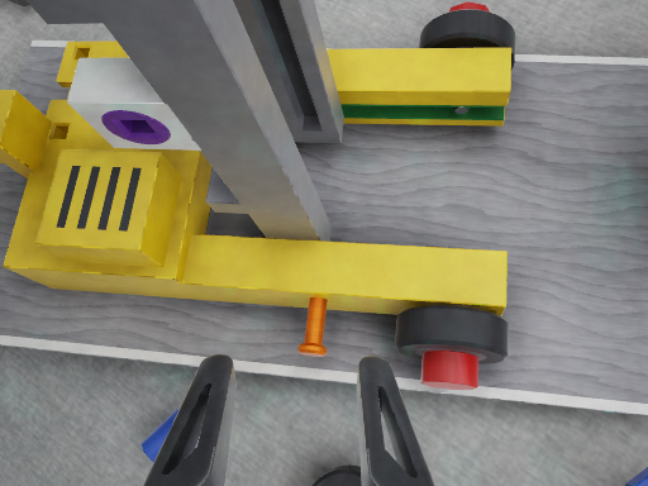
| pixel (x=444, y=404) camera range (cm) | 18.7 |
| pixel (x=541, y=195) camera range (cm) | 19.1 |
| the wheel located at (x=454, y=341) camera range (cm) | 15.0 |
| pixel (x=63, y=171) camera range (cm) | 16.6 |
